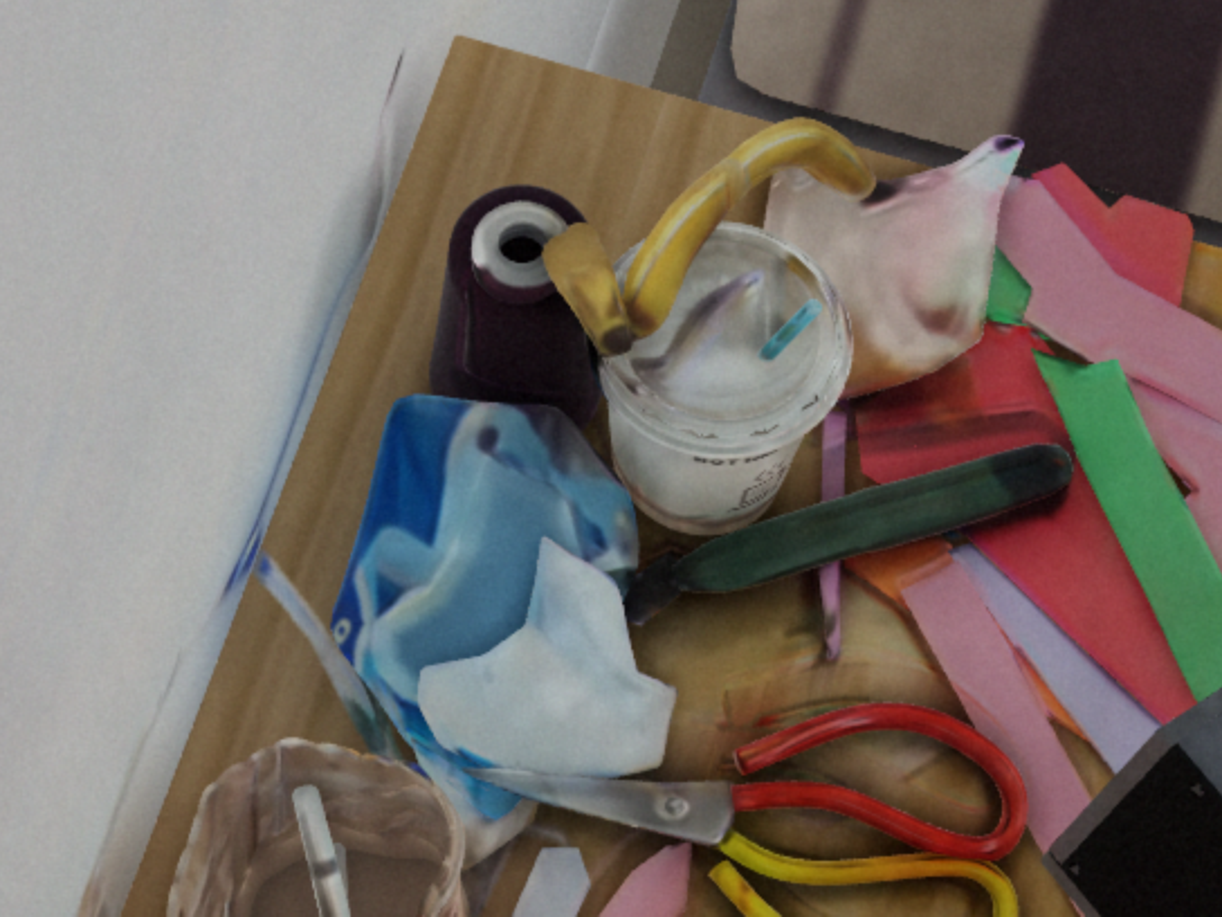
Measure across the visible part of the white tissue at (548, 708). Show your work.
Physical size ≈ 7.1 cm
Edges: (494, 768), (626, 623)
Size in the image = √((626 - 494)² + (768 - 623)²) = 196 px
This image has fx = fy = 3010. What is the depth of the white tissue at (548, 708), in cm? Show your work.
Distance = focal length · physical size / size in the image = 3010 · 7.1 / 196 = 109.0 cm
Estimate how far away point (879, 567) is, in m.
1.10
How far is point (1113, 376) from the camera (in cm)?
113.3
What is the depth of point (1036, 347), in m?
1.14
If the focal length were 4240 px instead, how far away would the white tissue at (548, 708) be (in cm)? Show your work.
Distance = focal length · physical size / size in the image = 4240 · 7.1 / 196 = 153.6 cm
